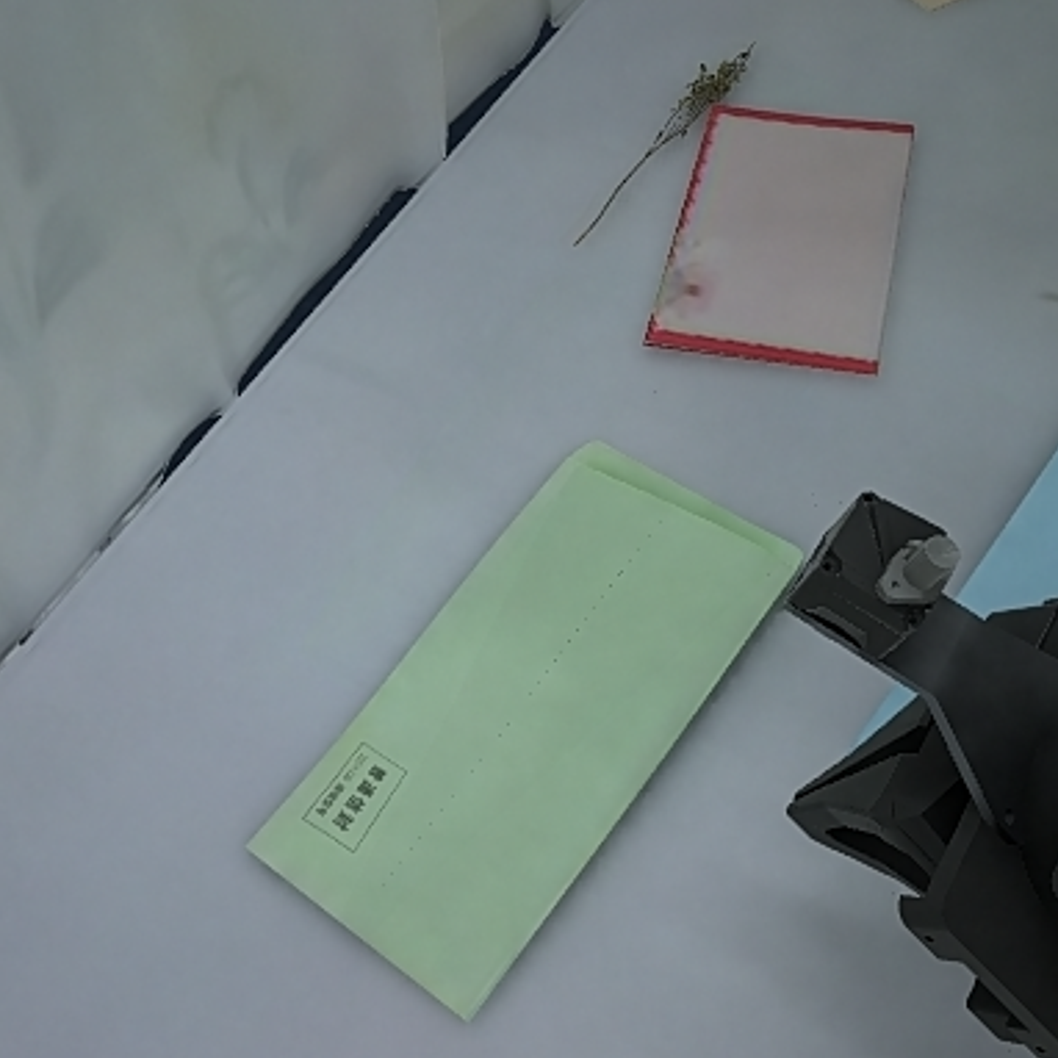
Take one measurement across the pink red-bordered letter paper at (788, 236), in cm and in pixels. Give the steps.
Actual span ~ 10.4 cm
Opposite edges: (678, 220), (894, 252)
Span in the image = sqrt((894 - 678)**2 + (252 - 220)**2) = 218 px
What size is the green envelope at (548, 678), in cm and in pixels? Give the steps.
Actual span ~ 23.2 cm
Opposite edges: (357, 934), (690, 490)
Span in the image = sqrt((690 - 357)**2 + (934 - 490)**2) = 555 px
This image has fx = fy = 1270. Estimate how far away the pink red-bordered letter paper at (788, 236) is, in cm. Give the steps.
Depth = focal length * actual span / span in the image = 1270 * 10.4 / 218 = 60.6 cm
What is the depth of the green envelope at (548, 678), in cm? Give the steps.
Depth = focal length * actual span / span in the image = 1270 * 23.2 / 555 = 53.1 cm
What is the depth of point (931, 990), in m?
0.431
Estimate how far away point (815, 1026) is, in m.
0.430
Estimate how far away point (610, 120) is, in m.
0.686
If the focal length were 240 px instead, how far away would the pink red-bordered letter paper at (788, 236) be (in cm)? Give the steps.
Depth = focal length * actual span / span in the image = 240 * 10.4 / 218 = 11.4 cm
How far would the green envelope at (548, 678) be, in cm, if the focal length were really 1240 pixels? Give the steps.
Depth = focal length * actual span / span in the image = 1240 * 23.2 / 555 = 51.8 cm
